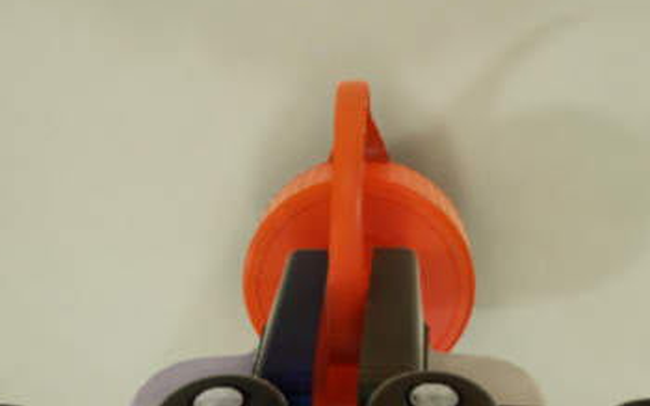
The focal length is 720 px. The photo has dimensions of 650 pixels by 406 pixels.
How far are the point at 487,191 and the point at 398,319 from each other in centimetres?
6.8

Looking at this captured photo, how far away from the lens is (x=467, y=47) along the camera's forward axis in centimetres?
13.3

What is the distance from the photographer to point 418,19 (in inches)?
5.18

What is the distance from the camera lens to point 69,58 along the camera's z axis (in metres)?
0.139

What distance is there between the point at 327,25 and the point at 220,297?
0.200ft

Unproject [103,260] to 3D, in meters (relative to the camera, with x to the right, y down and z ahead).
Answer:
(-0.046, 0.012, 0.152)

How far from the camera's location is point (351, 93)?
105mm

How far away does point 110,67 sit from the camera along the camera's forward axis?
13.9cm

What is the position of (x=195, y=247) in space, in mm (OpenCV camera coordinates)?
(-26, 9, 150)

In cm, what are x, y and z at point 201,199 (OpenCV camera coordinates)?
(-2.4, -0.1, 14.6)

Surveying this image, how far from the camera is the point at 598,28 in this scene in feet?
0.425

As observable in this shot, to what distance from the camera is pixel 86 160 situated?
0.145 meters

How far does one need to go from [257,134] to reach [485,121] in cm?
4.4

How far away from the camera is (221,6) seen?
0.134 m

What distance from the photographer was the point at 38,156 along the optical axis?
0.146m
